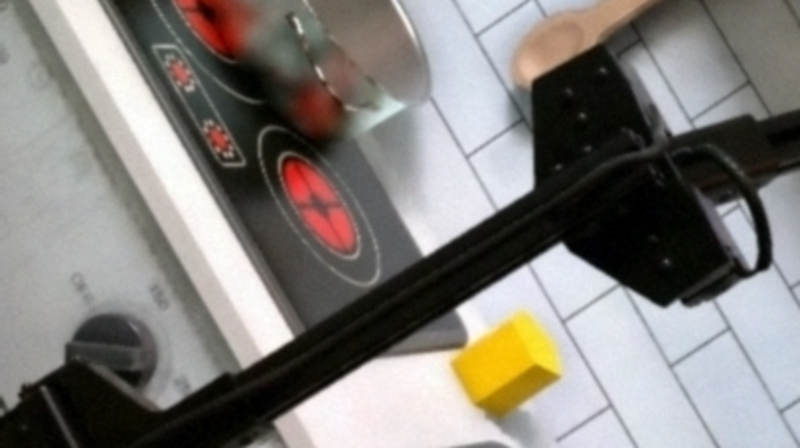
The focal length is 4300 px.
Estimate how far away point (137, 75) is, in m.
1.978
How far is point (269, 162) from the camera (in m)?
2.042
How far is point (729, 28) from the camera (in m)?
2.134
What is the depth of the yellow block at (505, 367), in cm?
221.4
